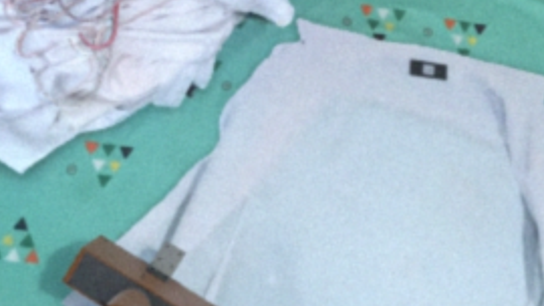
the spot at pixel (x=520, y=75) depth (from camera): 1.77m
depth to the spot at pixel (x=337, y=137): 1.70m
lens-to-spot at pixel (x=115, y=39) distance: 1.60m
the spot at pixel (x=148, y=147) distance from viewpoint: 1.65m
